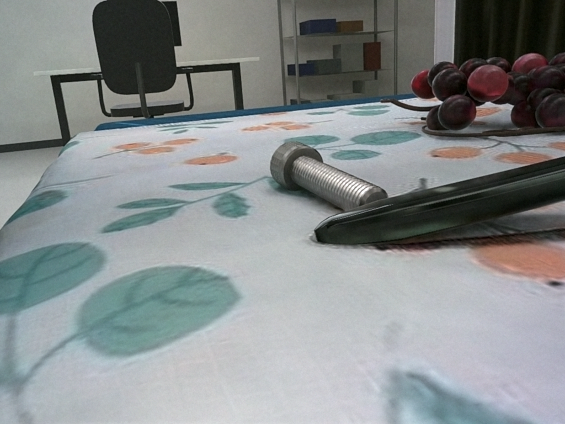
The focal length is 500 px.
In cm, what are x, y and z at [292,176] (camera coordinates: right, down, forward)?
(0.3, -1.1, 16.1)

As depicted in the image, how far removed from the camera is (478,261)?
0.339ft

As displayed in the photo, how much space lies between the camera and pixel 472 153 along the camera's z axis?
0.206 metres

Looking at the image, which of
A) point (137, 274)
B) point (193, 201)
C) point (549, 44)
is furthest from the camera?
point (549, 44)

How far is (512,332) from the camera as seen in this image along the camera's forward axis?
0.242 feet

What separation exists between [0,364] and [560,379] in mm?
79

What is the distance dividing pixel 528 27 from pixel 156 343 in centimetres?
91.6

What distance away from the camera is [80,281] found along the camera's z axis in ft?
0.333

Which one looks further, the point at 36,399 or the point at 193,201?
the point at 193,201

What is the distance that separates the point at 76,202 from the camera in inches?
6.80

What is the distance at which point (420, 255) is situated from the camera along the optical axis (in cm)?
10.7

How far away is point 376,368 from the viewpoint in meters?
0.066

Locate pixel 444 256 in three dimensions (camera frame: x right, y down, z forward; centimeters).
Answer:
(3.4, 0.9, 10.6)

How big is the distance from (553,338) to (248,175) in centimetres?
13.4

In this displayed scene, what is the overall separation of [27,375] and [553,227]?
114 millimetres

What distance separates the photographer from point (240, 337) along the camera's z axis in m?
0.076

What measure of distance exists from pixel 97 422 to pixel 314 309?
36 mm

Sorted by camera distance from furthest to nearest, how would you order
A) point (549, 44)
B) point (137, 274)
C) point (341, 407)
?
point (549, 44)
point (137, 274)
point (341, 407)

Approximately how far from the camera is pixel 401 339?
7.3 centimetres

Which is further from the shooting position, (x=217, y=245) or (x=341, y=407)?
(x=217, y=245)

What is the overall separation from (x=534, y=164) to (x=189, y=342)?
0.092 m

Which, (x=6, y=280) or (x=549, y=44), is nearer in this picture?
(x=6, y=280)

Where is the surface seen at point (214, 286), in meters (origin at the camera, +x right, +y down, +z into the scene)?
(-0.013, 0.014, 0.094)
